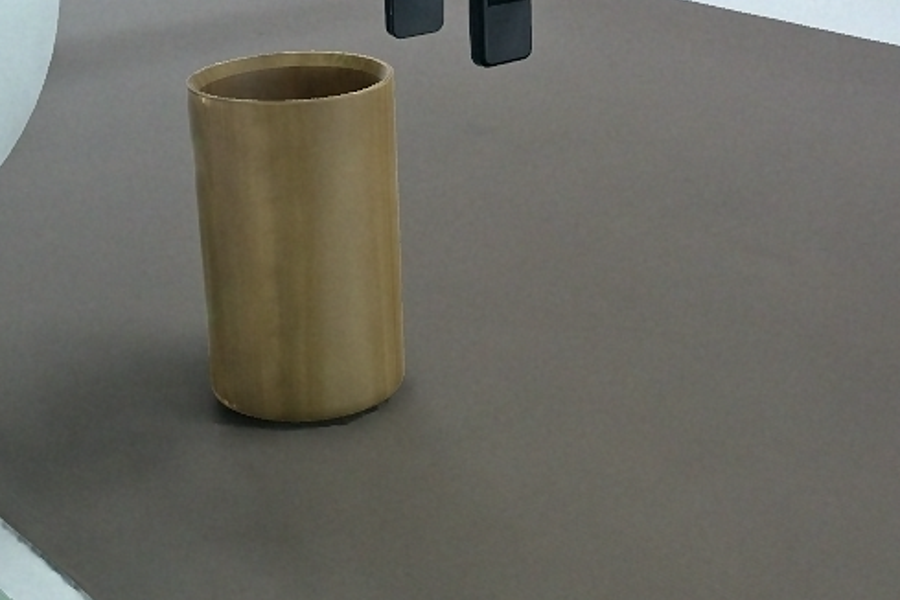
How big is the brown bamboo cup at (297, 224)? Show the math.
Physical size ~ 15.3 cm
Opposite edges: (287, 51), (310, 421)
Apparent size = sqrt((310 - 287)**2 + (421 - 51)**2) = 371 px
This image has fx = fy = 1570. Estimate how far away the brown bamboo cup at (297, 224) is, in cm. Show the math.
Depth = focal length * physical size / apparent size = 1570 * 15.3 / 371 = 64.7 cm
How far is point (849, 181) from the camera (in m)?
0.899
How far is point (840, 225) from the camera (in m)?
0.833
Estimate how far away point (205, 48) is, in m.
1.204
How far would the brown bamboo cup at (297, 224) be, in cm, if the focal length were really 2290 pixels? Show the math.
Depth = focal length * physical size / apparent size = 2290 * 15.3 / 371 = 94.4 cm
